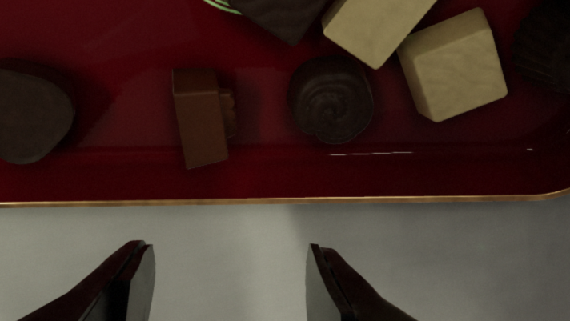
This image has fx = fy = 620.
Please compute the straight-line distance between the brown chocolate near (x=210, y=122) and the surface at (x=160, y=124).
3.0 cm
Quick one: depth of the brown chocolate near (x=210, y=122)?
18.4 cm
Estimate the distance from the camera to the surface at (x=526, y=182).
21.1 cm
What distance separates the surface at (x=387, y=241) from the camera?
24.1 cm
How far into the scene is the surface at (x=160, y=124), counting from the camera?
20.7 cm
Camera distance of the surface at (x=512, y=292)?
25.7 cm
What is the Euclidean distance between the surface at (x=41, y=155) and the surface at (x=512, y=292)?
19.0 cm
